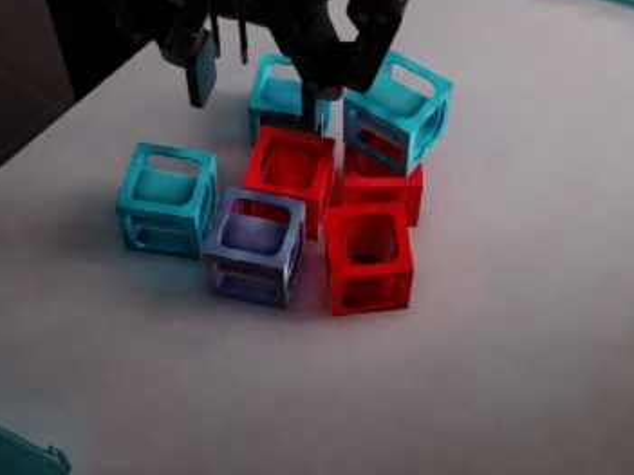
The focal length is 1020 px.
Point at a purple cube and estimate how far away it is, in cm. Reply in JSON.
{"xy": [226, 241], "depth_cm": 56.0}
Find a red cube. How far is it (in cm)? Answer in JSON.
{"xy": [380, 237], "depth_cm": 58.1}
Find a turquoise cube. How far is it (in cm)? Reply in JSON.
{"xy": [380, 112], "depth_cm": 55.5}
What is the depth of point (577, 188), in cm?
64.6
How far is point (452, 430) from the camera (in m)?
0.543
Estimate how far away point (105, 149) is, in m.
0.636
